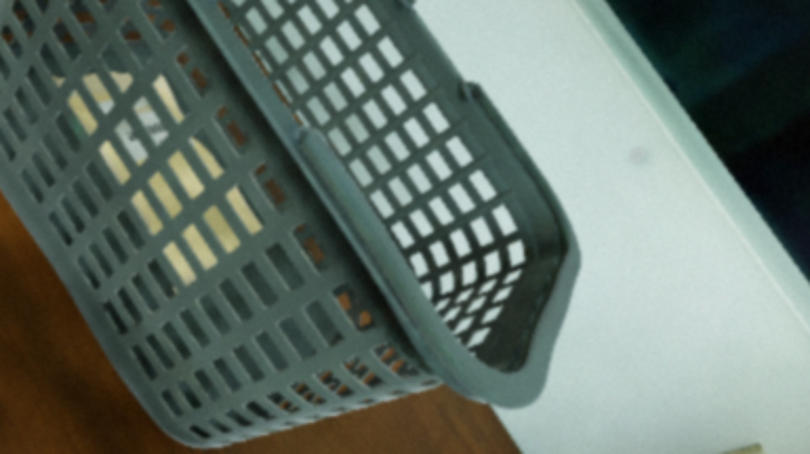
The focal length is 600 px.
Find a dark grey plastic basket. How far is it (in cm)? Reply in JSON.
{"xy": [9, 93], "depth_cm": 39.5}
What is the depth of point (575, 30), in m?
0.65
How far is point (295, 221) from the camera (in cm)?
30.3
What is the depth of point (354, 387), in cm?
32.6
